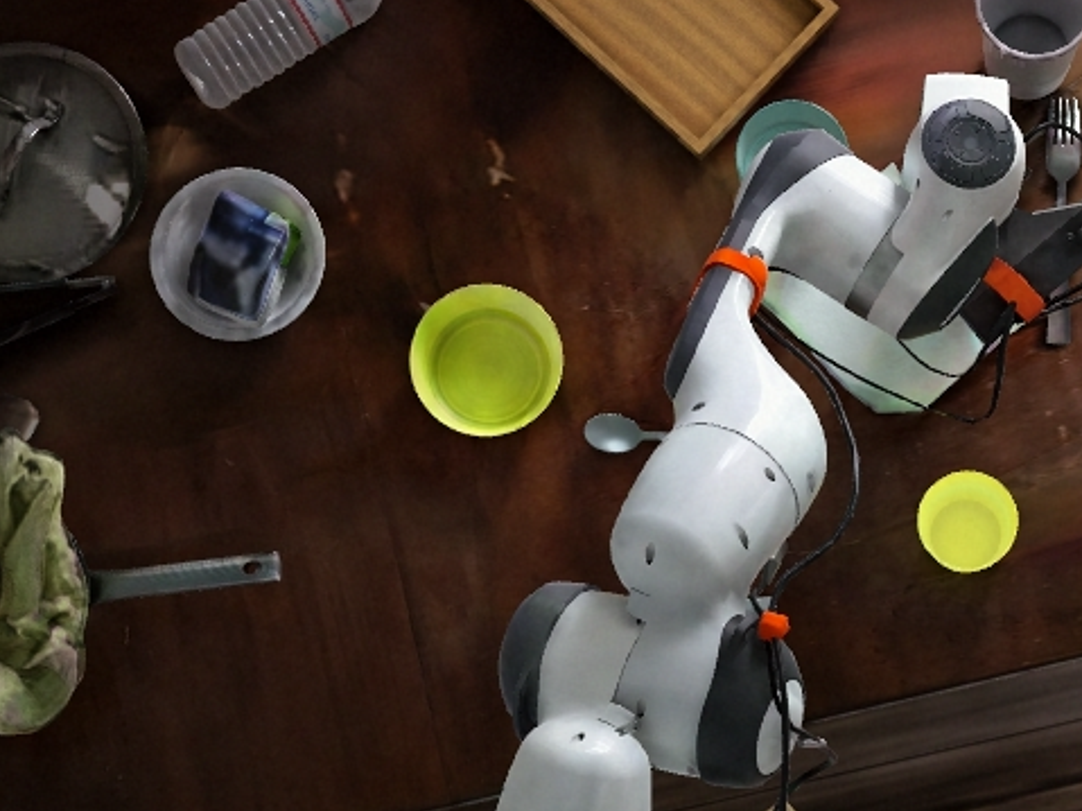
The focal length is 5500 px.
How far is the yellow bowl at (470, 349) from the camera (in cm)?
427.8
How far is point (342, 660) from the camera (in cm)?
426.8
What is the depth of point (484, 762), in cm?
425.5
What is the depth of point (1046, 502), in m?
4.278
